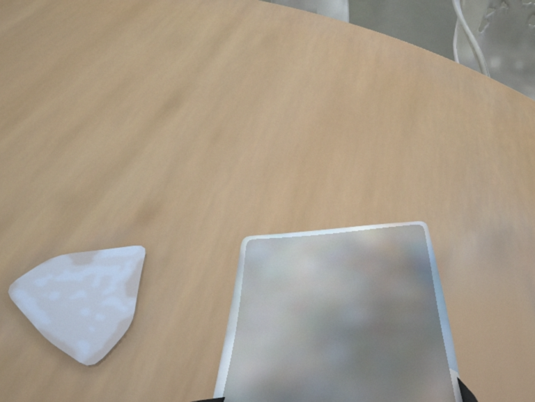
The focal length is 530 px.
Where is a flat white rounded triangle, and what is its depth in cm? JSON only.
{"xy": [76, 294], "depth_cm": 25.1}
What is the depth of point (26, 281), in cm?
25.3
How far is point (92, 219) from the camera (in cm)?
29.1
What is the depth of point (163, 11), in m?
0.489
